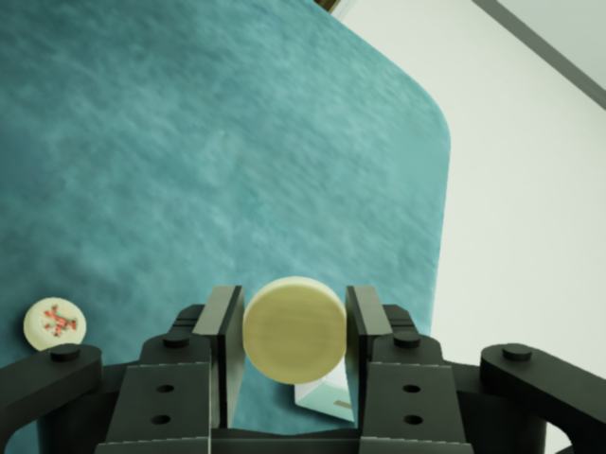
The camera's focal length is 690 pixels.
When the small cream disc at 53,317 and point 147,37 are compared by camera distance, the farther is point 147,37.
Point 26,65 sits 0.401 m from the camera.
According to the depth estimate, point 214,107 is 0.482 m from the camera.
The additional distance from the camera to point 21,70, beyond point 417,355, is 0.278 m.
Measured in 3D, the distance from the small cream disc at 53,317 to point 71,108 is 0.149 m.
